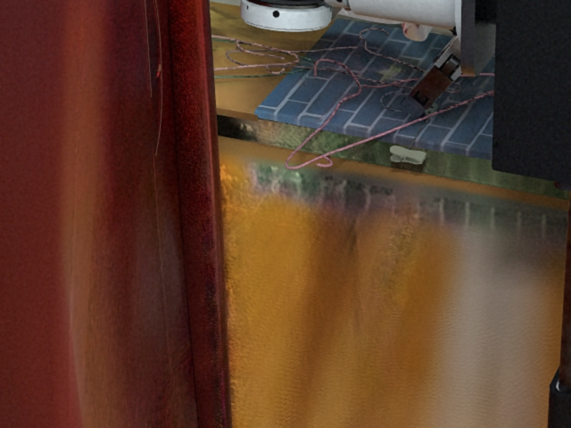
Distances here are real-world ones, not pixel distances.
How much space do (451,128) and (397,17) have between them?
66.6 cm

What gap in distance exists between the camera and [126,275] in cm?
271.1

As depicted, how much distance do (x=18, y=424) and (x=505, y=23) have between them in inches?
36.68

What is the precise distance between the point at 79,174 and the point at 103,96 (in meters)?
0.112

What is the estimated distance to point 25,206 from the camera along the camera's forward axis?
2.390 m

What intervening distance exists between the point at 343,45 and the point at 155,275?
467mm

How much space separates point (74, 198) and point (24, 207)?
0.441 feet

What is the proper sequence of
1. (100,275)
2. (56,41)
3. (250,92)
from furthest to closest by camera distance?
1. (250,92)
2. (100,275)
3. (56,41)

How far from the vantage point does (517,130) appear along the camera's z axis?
2.000 meters

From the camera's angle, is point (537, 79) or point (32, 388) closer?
point (537, 79)

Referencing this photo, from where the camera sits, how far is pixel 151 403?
287.4cm

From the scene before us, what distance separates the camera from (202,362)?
299.2 cm

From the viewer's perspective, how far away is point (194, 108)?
2.741 meters

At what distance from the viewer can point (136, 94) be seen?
8.620 feet

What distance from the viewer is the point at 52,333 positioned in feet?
8.299

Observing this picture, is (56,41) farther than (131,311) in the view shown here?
No

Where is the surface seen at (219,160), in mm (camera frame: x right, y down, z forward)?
(-100, -81, 2802)

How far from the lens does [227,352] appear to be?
2.987 metres

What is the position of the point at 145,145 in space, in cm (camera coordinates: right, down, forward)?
(-20.1, -9.8, 268.8)

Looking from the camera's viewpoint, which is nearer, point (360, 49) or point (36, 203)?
point (36, 203)

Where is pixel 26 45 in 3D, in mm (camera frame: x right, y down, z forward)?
(-320, -208, 2312)

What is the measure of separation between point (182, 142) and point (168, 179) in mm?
60

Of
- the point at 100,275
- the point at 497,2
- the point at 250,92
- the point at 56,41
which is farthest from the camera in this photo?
the point at 250,92
